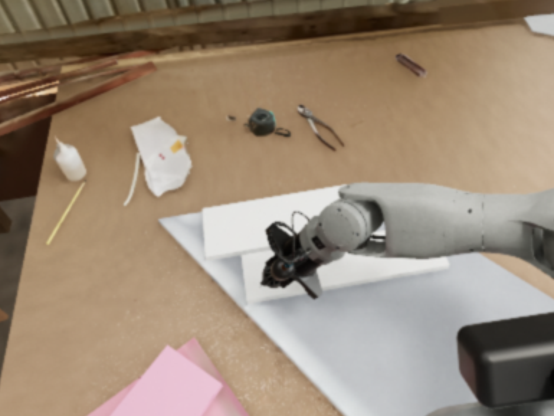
Input: the white paper at <163, 159> vs point <216, 271>, which is further away
Output: The white paper at <163, 159>
Input: point <180, 182> vs point <471, 311>, which is further away
Output: Point <180, 182>
Input: point <258, 242> vs point <469, 226>, which is further away
Output: Point <258, 242>
